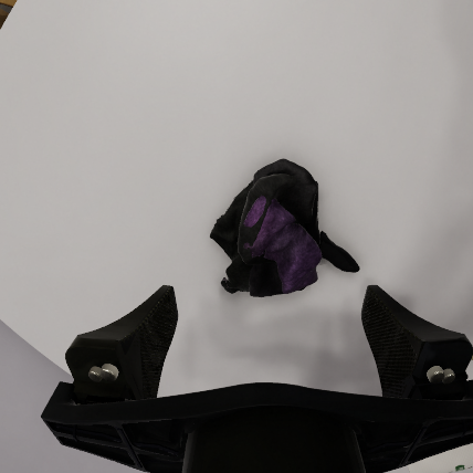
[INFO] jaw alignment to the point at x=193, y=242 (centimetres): 5.4 left, 0.1 up
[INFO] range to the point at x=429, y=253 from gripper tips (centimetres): 14.4
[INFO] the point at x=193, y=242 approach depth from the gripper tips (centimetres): 7.1
